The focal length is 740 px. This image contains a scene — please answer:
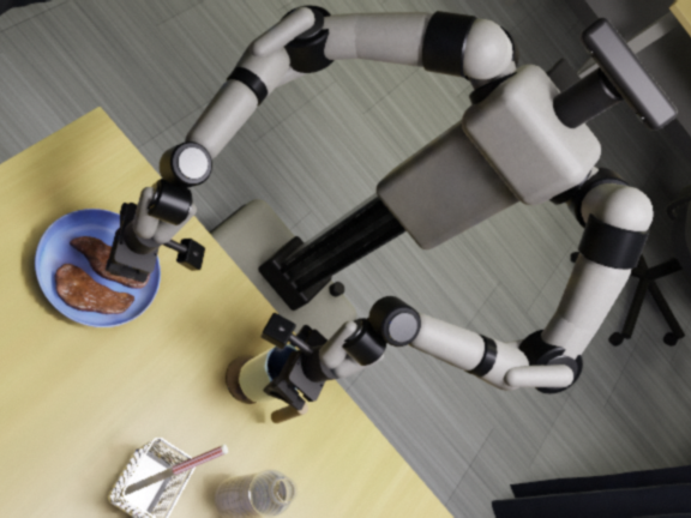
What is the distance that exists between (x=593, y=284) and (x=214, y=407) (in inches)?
25.95

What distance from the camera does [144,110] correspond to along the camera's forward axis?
2.268m

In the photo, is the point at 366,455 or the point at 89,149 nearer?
the point at 89,149

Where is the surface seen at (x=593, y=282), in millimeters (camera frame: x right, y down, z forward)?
(372, 35, 1141)

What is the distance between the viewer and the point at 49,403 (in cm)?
114.4

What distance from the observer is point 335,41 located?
1.127 meters

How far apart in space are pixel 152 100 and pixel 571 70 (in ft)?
4.588

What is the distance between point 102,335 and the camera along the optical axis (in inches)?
48.28

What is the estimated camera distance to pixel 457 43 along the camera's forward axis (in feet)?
3.504

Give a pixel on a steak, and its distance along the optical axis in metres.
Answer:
[88,296], 1.212 metres

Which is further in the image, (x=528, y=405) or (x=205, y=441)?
(x=528, y=405)

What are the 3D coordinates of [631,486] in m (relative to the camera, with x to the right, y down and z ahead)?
(0.826, 0.657, 2.196)

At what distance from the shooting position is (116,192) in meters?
1.328

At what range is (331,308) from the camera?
2154mm

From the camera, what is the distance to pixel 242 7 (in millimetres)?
2633

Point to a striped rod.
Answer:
(190,462)

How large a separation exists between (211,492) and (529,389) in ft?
5.823

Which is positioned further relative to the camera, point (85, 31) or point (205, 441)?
point (85, 31)

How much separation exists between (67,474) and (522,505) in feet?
5.433
